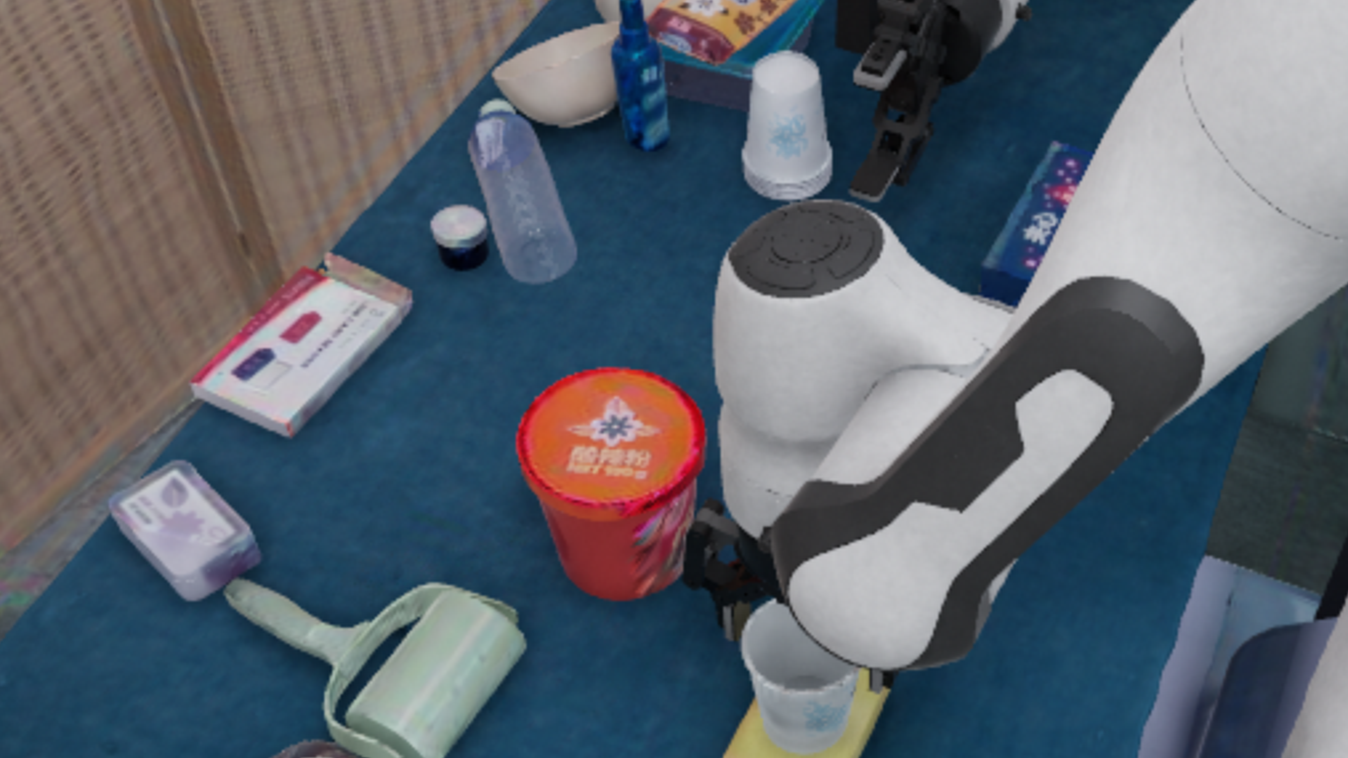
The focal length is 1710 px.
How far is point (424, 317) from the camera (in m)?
1.30
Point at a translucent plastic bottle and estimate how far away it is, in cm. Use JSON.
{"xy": [535, 211], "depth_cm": 130.1}
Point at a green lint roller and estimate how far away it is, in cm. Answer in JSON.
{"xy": [479, 642], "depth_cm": 106.6}
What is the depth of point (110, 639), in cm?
110.4
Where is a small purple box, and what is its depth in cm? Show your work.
Location: (174, 514)
Endpoints: (151, 560), (220, 497)
Size in the image = √((220 - 151)² + (560 - 497)²) = 93 px
True size ≈ 5.9 cm
Distance = focal length · true size / size in the image = 1710 · 5.9 / 93 = 108.5 cm
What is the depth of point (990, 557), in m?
0.67
